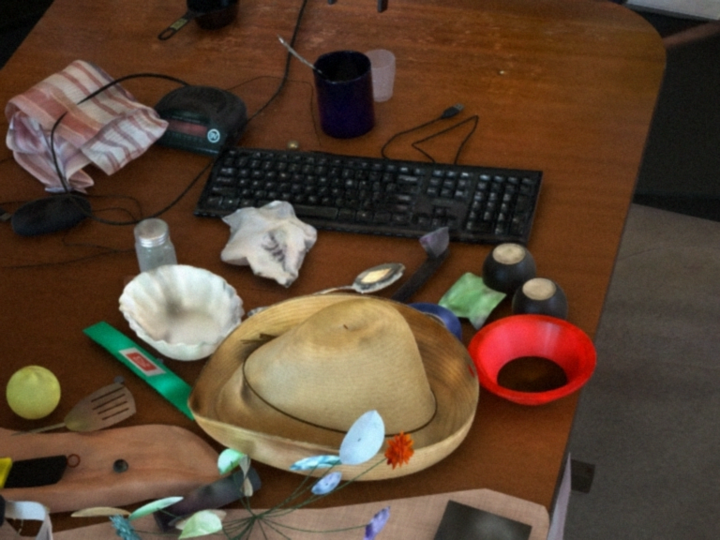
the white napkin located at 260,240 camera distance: 2.21 m.
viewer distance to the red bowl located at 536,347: 2.04 m.
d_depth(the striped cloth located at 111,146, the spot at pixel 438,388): 0.36 m.
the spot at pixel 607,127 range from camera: 2.39 m.
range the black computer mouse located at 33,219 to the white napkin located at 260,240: 0.32 m.
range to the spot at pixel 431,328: 2.01 m.
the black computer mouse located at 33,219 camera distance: 2.29 m.
